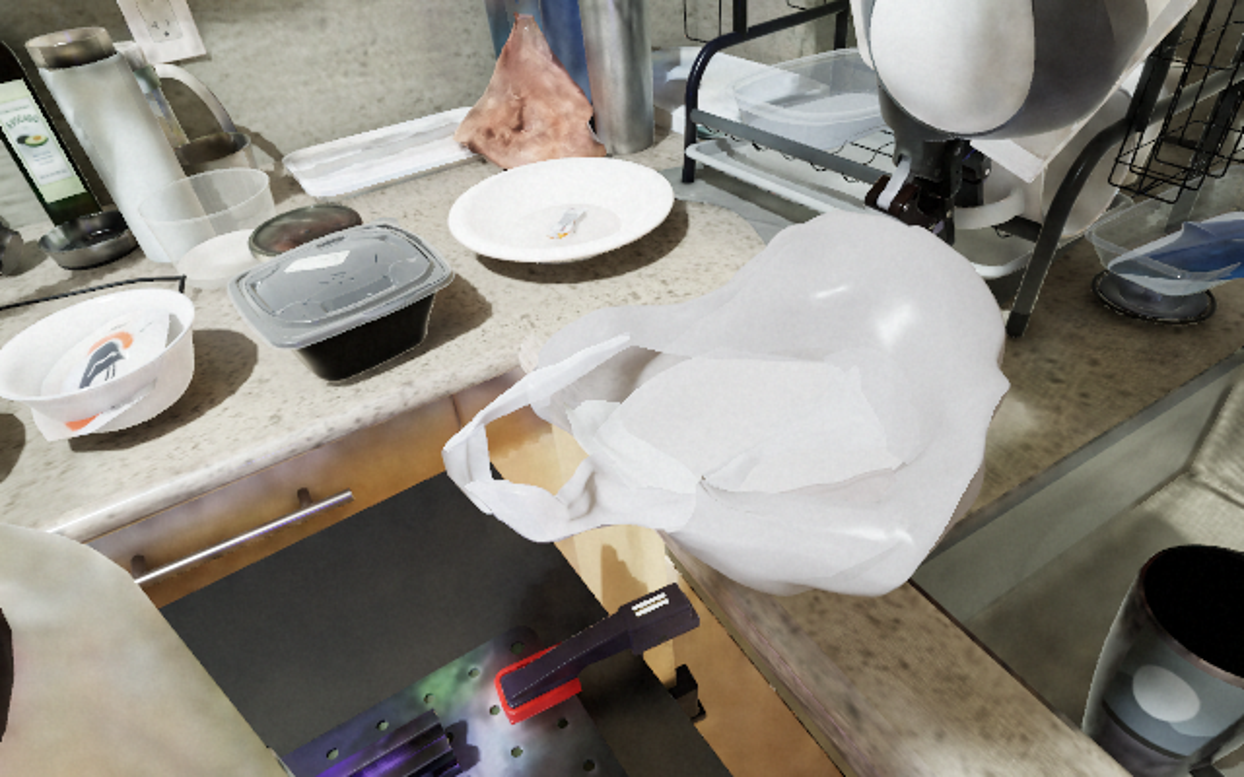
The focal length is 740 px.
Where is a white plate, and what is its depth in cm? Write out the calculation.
Position in the image: (621, 195)
Edges: (450, 210), (670, 210)
Span in the image = 670 - 450 = 220 px
Actual span ≈ 22.3 cm
Depth = focal length × actual span / span in the image = 740 × 22.3 / 220 = 75.0 cm
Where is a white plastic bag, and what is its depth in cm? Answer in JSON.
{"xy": [759, 391], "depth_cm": 55.4}
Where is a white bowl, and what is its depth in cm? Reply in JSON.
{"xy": [34, 342], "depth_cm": 59.2}
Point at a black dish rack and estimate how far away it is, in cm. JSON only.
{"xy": [1134, 232], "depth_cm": 57.1}
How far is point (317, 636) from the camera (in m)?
0.436
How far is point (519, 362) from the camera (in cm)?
63.9
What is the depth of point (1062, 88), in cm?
25.5
